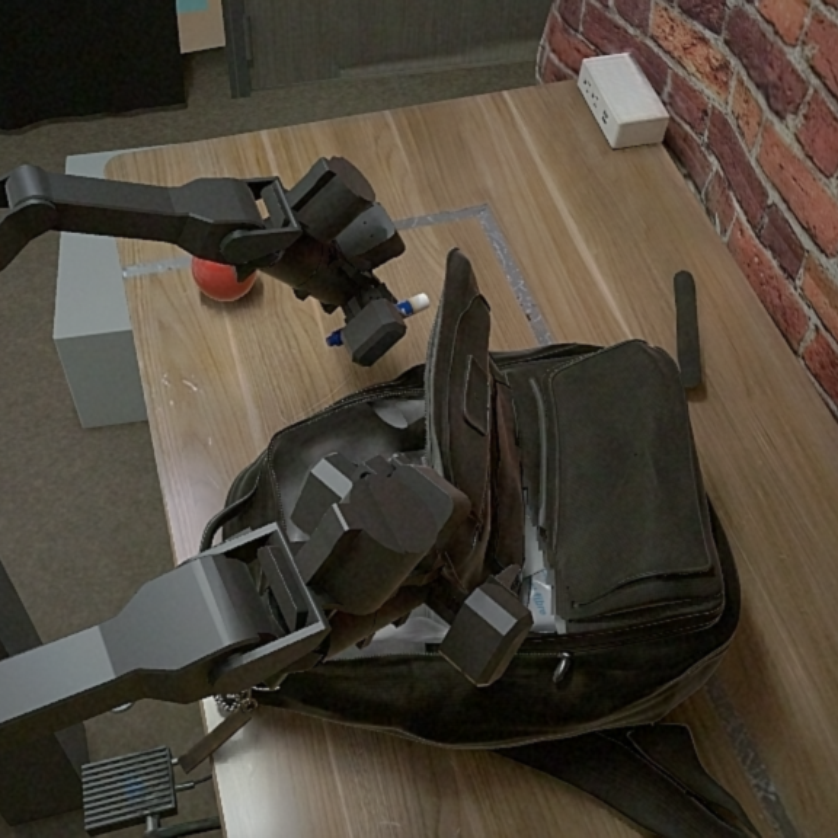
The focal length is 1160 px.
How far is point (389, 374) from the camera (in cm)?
132.9
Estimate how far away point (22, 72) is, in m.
2.75
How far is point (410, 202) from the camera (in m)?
1.49
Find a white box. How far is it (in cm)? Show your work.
Position in the image: (621, 92)
Endpoints: (593, 115), (650, 84)
Span in pixels = sqrt((650 - 593)^2 + (115 - 84)^2) = 65 px
Real span ≈ 8.2 cm
Depth = focal length * real span / span in pixels = 1160 * 8.2 / 65 = 146.3 cm
